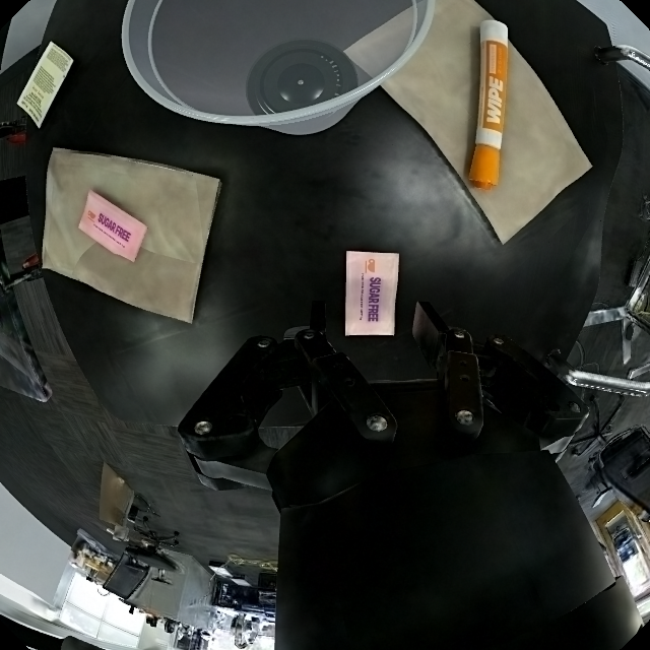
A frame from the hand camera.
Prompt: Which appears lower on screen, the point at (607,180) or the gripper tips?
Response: the gripper tips

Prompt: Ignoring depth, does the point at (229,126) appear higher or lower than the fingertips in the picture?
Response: higher

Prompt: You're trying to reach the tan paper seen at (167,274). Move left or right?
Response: left

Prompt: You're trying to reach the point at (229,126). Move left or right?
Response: left

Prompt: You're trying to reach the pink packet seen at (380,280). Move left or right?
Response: right

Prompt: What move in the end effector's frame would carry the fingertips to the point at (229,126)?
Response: left 3.3 inches, up 4.4 inches and forward 1.5 inches

